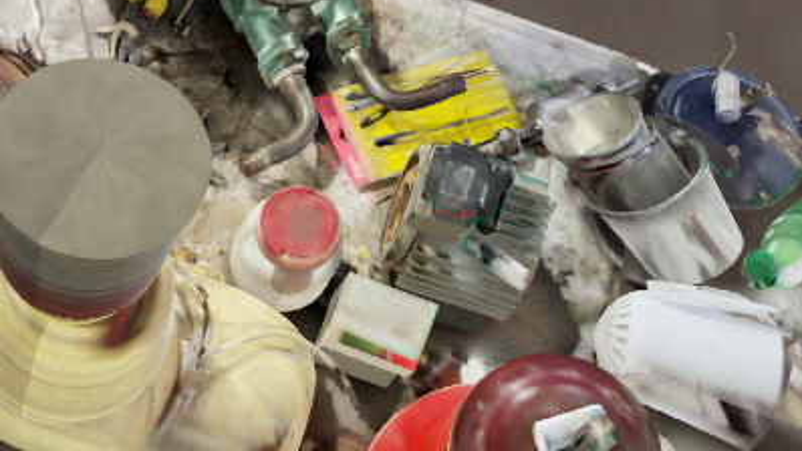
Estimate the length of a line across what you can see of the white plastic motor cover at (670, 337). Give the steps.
True size ~ 18.5 cm
Opposite edges: (606, 308), (785, 390)
Size in pixels = sqrt((785 - 606)**2 + (390 - 308)**2) = 197 px
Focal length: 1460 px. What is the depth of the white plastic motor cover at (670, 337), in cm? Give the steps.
Distance from the camera = focal length * true size / size in pixels = 1460 * 18.5 / 197 = 137.1 cm
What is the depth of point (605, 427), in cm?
104.4
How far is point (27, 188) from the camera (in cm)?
88.7
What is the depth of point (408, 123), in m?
1.480
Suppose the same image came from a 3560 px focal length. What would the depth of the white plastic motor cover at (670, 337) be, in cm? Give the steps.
Distance from the camera = focal length * true size / size in pixels = 3560 * 18.5 / 197 = 334.3 cm
